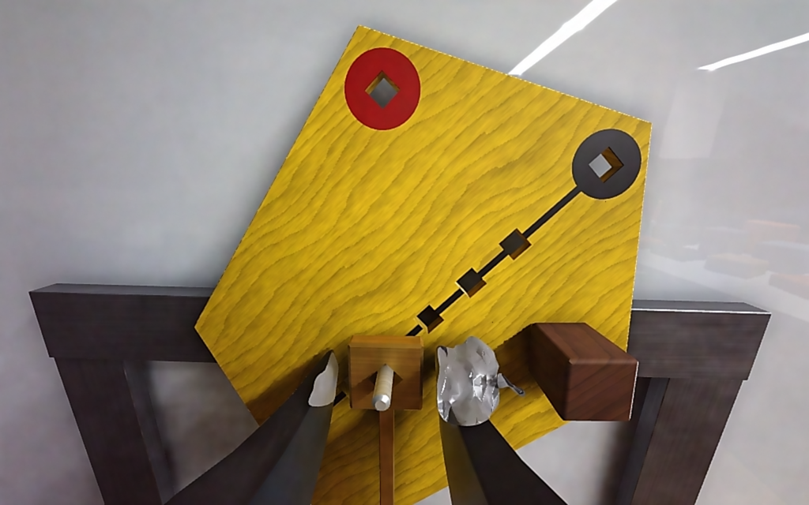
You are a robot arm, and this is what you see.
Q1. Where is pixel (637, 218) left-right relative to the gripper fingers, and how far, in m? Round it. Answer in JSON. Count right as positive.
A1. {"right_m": 0.08}

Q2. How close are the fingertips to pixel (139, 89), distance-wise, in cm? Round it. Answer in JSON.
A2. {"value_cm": 14}

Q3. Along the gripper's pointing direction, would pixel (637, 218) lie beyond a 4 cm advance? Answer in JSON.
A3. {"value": false}

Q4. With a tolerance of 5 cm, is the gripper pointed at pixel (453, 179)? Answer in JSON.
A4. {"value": false}

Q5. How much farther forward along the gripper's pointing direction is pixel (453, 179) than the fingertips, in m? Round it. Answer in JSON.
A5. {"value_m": 0.02}

